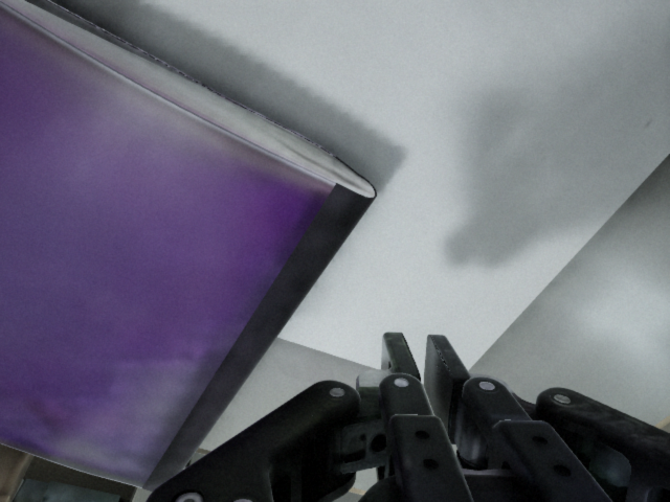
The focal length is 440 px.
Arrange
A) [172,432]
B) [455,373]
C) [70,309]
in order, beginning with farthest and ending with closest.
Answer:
[172,432], [70,309], [455,373]

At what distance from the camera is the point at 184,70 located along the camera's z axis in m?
0.16

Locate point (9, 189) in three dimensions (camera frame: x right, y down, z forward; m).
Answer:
(-0.120, -0.023, 0.163)

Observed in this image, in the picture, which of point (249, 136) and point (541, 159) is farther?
point (541, 159)

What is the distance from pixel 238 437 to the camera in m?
0.10

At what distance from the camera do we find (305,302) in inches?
8.63

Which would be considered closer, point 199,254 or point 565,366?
point 199,254

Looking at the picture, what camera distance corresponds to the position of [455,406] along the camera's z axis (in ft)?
0.43

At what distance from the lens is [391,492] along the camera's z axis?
86 mm

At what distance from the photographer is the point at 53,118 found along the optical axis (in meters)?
0.14

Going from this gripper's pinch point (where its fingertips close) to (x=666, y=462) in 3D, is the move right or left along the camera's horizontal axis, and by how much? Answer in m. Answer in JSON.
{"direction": "right", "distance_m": 0.042}

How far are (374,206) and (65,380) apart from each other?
0.18 metres

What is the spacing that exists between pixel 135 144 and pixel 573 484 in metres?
0.15

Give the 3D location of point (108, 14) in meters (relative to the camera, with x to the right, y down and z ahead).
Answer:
(-0.076, -0.079, 0.149)

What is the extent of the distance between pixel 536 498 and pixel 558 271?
0.487 feet

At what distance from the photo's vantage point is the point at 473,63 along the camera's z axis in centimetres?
15.7

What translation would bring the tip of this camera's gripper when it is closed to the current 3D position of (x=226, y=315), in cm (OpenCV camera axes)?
(-7.6, -1.3, 2.0)

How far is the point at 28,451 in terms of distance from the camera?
0.879ft

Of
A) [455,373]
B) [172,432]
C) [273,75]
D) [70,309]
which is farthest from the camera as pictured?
[172,432]

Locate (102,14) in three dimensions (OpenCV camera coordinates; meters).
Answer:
(-0.078, -0.079, 0.149)

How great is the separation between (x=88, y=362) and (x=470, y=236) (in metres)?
0.19

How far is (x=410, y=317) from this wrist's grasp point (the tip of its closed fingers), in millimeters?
56

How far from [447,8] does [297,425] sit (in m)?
0.14

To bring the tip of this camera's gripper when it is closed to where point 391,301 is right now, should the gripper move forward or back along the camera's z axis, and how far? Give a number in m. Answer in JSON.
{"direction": "forward", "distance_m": 0.050}

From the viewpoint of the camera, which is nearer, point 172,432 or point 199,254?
point 199,254

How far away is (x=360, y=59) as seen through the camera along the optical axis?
0.16 metres

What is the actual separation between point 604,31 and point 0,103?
0.664ft
